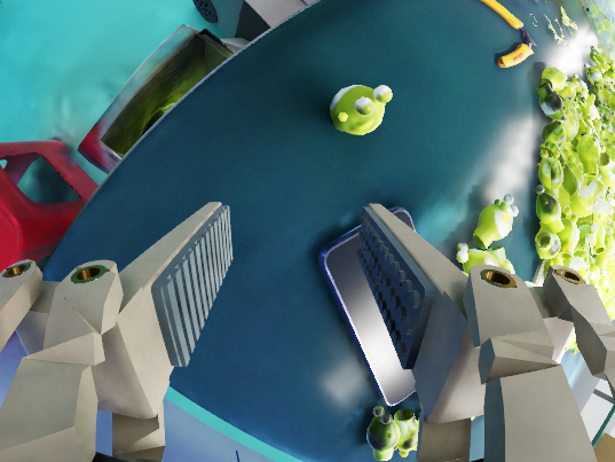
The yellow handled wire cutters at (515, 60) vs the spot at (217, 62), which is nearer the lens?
yellow handled wire cutters at (515, 60)

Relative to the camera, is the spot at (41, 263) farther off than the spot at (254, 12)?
yes

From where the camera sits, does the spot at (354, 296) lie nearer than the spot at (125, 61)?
yes

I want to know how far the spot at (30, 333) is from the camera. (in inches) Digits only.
1.4

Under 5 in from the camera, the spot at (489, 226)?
no

